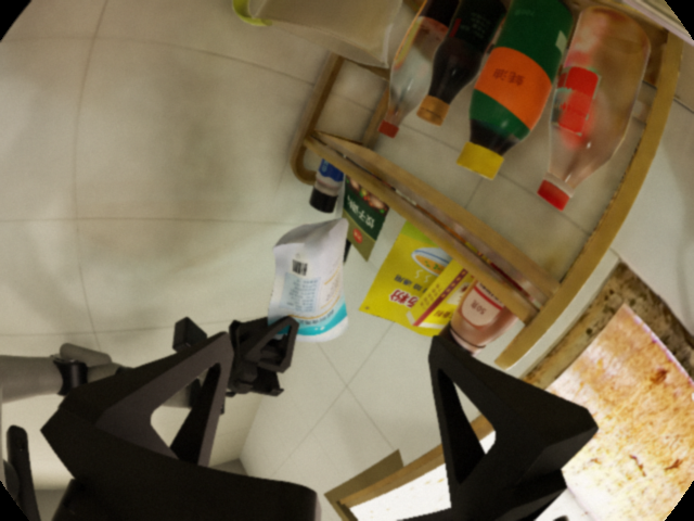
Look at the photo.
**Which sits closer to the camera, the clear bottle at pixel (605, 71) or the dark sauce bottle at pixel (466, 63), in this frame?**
the clear bottle

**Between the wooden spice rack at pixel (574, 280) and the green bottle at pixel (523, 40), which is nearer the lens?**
the wooden spice rack

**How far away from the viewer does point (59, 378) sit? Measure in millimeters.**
263 millimeters

